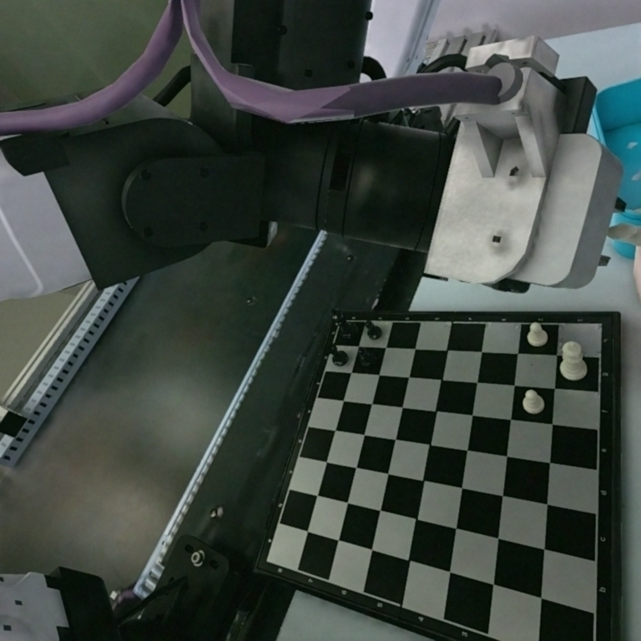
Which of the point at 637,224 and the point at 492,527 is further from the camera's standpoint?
the point at 637,224

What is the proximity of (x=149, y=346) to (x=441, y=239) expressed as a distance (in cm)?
62.5

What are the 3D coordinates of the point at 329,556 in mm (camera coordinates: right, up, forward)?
(8, -202, 408)

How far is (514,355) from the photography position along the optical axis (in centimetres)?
43.0

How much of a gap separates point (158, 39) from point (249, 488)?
0.439 meters

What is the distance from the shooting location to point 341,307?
0.572 m

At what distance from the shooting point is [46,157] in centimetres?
15.4

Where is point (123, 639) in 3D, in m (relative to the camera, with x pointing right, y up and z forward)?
(-0.155, -0.251, 0.373)

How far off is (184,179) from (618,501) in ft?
1.179

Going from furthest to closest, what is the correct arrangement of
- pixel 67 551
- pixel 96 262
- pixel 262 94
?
pixel 67 551 > pixel 96 262 > pixel 262 94

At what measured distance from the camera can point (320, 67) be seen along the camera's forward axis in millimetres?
195

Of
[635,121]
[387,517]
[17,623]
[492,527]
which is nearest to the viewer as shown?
[17,623]

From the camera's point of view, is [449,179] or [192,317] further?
[192,317]

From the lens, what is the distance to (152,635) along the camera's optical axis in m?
0.393

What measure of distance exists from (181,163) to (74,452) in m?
0.609

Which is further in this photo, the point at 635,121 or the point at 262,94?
the point at 635,121

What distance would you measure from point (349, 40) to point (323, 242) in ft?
1.495

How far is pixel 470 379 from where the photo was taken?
0.437 m

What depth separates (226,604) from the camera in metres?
0.436

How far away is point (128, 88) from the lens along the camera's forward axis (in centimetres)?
14.1

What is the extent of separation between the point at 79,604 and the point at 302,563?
175mm

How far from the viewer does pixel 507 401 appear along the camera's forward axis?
16.18 inches

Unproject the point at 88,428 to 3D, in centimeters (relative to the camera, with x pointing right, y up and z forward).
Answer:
(-32.5, -15.2, 66.7)
